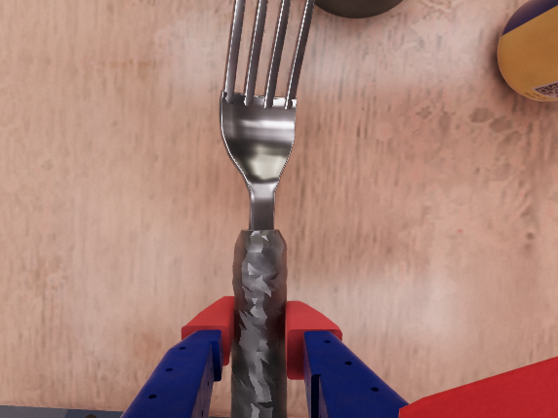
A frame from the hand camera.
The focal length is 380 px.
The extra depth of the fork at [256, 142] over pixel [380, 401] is 0.051 metres.
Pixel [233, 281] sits 0.120 metres from the camera.
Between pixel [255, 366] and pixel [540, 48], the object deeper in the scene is pixel [540, 48].
